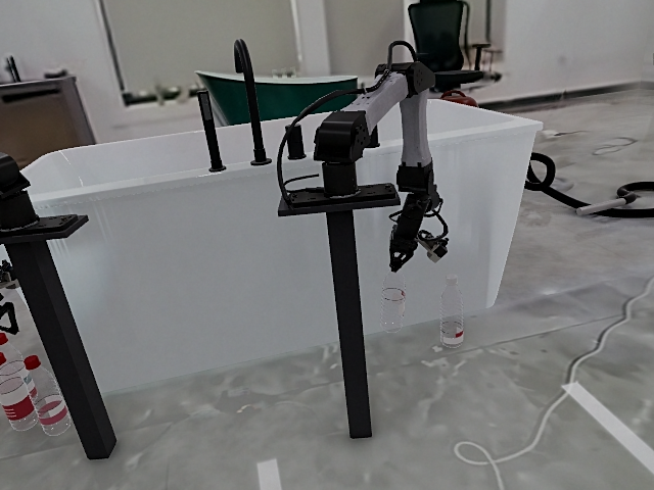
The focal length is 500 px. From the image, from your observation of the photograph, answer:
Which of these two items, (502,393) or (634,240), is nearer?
(502,393)

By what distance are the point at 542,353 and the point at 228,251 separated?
2.943ft

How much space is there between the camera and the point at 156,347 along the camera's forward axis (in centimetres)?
138.6

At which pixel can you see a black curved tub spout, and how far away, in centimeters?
[240, 51], 120.2 centimeters

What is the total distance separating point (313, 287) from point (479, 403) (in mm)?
535

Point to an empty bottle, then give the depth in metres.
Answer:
(393, 312), 1.348 metres

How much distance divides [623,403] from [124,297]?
4.126 feet

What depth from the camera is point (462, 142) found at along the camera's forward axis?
1357mm

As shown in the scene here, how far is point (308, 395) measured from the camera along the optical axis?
1302 millimetres

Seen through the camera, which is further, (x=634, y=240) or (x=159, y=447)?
(x=634, y=240)

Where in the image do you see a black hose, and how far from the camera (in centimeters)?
(574, 203), 228.8 centimeters

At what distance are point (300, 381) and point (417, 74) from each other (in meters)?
0.838

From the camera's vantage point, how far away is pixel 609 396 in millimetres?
1188

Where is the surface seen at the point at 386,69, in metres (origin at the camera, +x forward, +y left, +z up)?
(1.009, -0.121, 0.355)

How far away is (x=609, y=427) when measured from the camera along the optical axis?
3.616 ft

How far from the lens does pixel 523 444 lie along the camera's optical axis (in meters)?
1.082

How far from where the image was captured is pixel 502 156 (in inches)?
55.48

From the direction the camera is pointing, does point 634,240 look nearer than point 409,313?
No

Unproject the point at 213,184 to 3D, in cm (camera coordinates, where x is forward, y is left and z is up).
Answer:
(125.3, 28.7, 15.3)

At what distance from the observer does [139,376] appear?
4.616 ft
